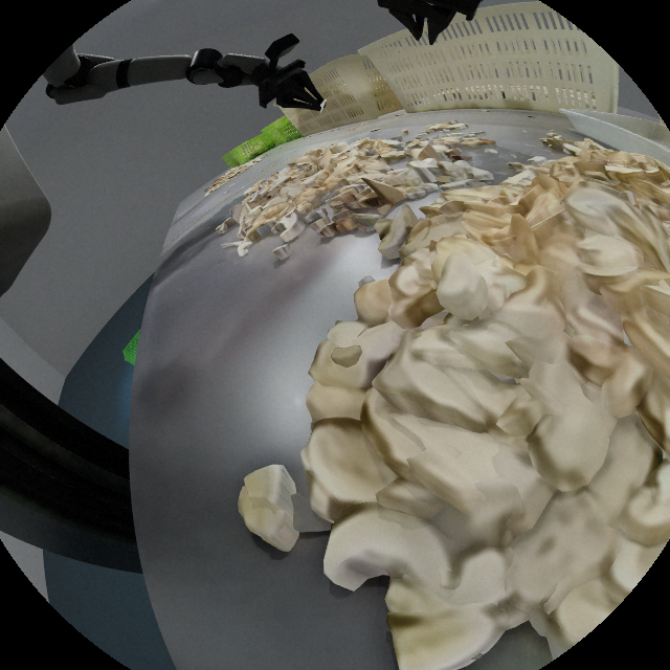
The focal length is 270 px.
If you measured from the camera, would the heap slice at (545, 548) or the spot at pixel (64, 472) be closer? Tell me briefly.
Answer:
The closer one is the heap slice at (545, 548).
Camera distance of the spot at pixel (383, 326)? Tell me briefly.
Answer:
The depth is 8.0 centimetres.
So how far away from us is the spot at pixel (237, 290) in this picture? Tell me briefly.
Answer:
About 15.4 centimetres.
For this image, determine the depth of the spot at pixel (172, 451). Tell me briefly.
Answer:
It's about 9.1 centimetres away.
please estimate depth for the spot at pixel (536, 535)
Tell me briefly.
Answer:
3.1 centimetres.
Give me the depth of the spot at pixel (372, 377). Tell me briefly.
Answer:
Roughly 7.2 centimetres.
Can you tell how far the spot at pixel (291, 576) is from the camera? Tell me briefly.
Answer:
4.9 centimetres or so.
